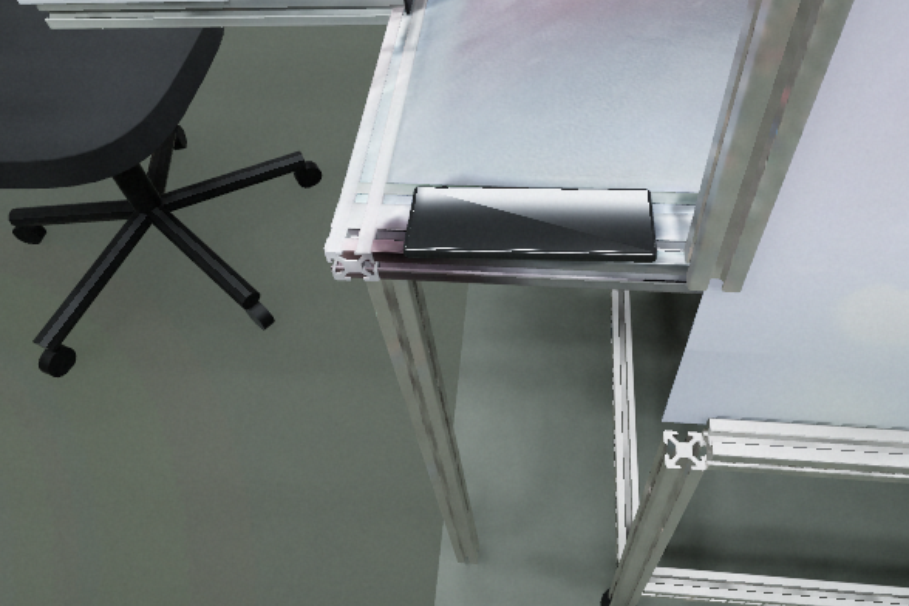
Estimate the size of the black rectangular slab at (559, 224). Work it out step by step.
Physical size: about 15.1 cm
Endpoints: (408, 221), (655, 226)
Apparent size = sqrt((655 - 408)^2 + (226 - 221)^2) = 247 px
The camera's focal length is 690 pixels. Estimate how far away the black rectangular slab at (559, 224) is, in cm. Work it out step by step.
Distance = focal length * physical size / apparent size = 690 * 15.1 / 247 = 42.2 cm
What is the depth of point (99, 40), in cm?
110.1
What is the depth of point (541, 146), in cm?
48.1
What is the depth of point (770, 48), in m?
0.270
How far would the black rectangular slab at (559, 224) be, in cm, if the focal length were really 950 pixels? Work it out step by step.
Distance = focal length * physical size / apparent size = 950 * 15.1 / 247 = 58.1 cm
